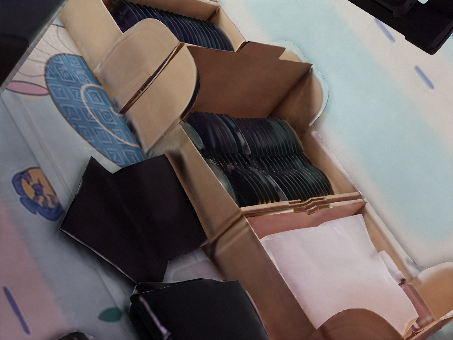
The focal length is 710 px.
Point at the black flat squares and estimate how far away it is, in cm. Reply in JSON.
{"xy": [108, 222], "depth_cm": 58.6}
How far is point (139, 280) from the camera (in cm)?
56.9
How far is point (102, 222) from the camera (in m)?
0.58
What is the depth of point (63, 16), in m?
0.77
